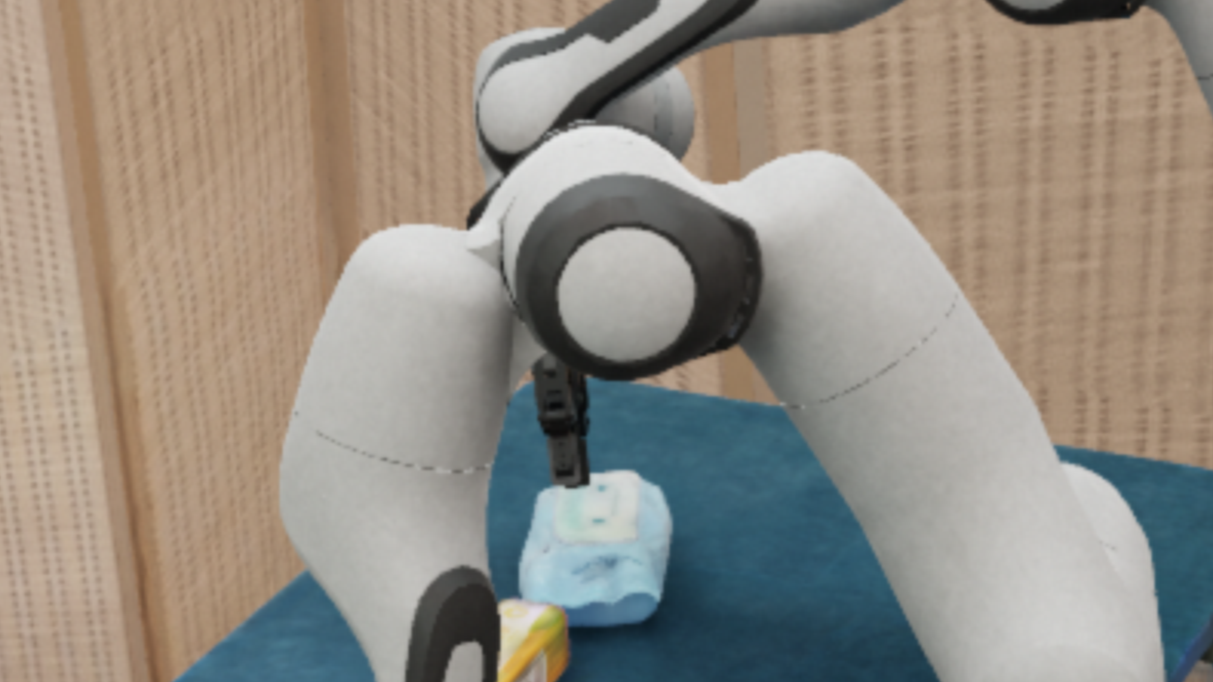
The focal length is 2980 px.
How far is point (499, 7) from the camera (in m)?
3.132
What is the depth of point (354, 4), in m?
3.246
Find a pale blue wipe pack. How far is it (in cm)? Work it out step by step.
Location: (600, 582)
Endpoints: (525, 548), (669, 548)
Span in pixels = 669 - 525 = 144 px
Actual span ≈ 11.7 cm
Depth = focal length · actual span / span in pixels = 2980 · 11.7 / 144 = 242.1 cm
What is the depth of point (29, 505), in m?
2.894
